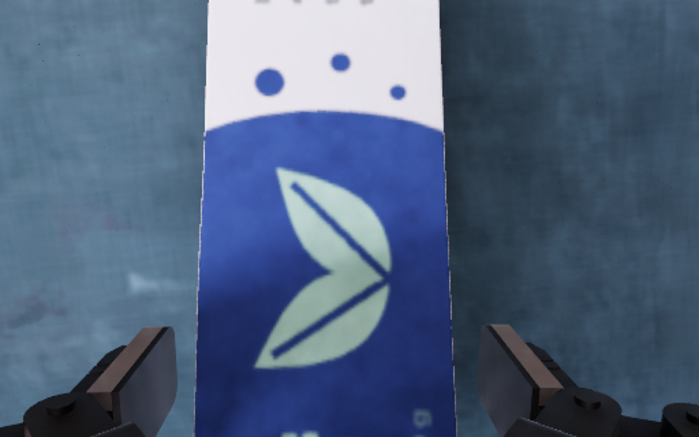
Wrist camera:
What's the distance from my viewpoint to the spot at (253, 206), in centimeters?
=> 11.3
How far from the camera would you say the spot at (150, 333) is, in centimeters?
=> 13.3
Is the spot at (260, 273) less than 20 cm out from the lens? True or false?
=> true
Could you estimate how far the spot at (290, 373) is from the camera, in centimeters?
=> 10.7
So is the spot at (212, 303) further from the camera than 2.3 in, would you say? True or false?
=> true
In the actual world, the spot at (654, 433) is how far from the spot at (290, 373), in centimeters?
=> 7.1
